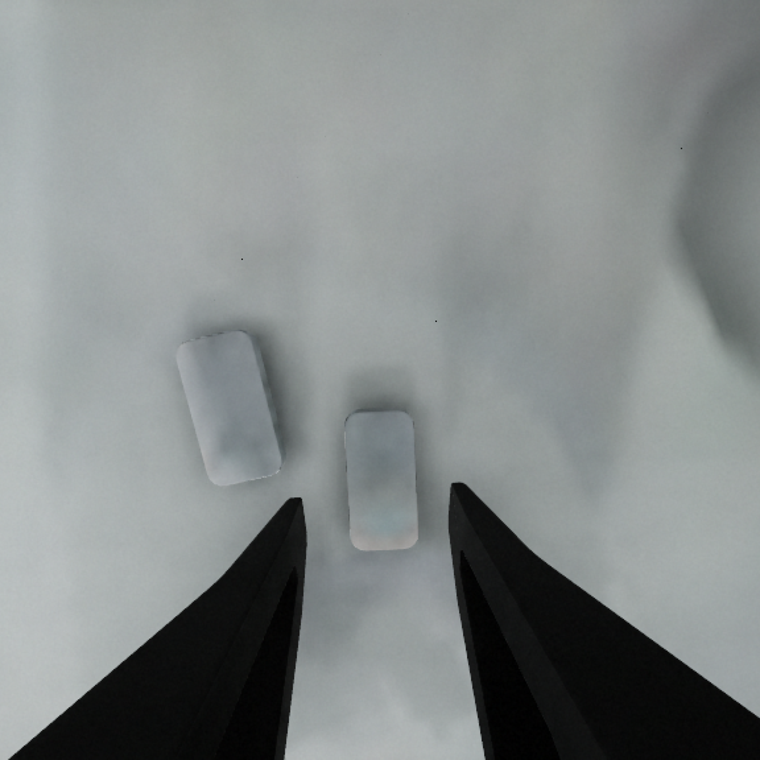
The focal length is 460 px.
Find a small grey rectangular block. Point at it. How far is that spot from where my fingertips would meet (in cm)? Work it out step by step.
Where the fingertips would meet: at (376, 510), depth ≈ 11.1 cm
Small grey rectangular block: at (368, 458), depth ≈ 11.6 cm
Ahead = object depth − fingertip depth = 11.6 − 11.1 = 0.5 cm
Right of the fingertips ≈ -0.2 cm
Down from the fingertips ≈ -1.1 cm
Distance = √(ahead² + right² + down²) = √(0.5² + (-0.2)² + (-1.1)²) = 1.2 cm
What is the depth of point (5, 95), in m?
0.114
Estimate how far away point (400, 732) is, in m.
0.129
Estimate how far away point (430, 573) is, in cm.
12.5
